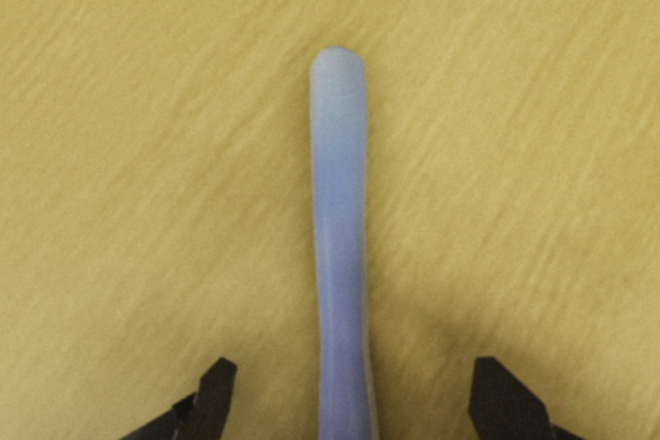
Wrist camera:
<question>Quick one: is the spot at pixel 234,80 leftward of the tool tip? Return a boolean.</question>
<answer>true</answer>
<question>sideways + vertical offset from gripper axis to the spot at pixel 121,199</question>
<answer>52 mm left, 4 mm up</answer>
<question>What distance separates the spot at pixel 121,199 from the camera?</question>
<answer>approximately 166 mm</answer>
